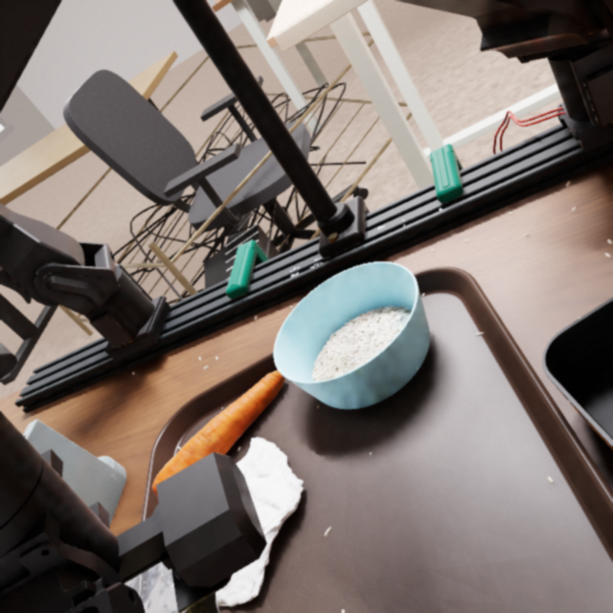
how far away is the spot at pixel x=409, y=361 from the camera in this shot 0.435m
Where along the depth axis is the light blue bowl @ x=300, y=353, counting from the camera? 0.503m
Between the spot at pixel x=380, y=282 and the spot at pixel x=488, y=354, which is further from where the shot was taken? the spot at pixel x=380, y=282
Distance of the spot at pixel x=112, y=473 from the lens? 0.550m
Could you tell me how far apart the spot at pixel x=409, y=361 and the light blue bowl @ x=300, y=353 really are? 0.101m
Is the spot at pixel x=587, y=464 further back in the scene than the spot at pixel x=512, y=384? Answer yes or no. no
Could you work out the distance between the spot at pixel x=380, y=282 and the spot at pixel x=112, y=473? 0.281m
